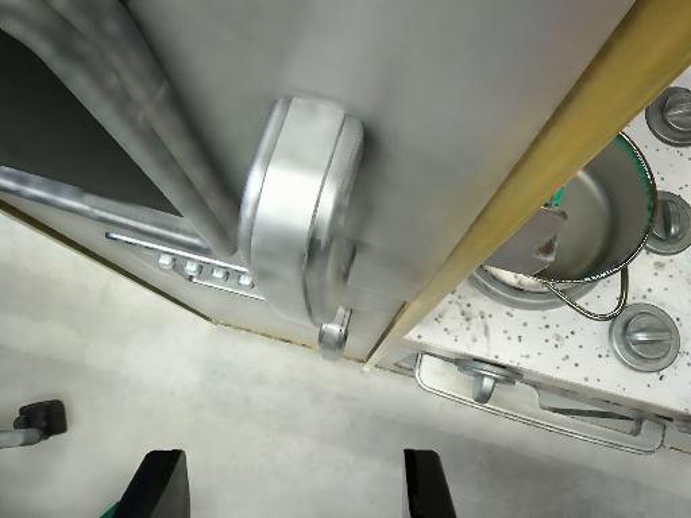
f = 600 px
In this picture, how far from the camera is the oven knob @ [482, 393]?
About 48.7 cm.
Please compute the straight-line distance between the oven knob @ [482, 393] and the hob knob @ [649, 346].
About 13.0 cm.
distance from camera to pixel [219, 95]?
About 12.1 cm.
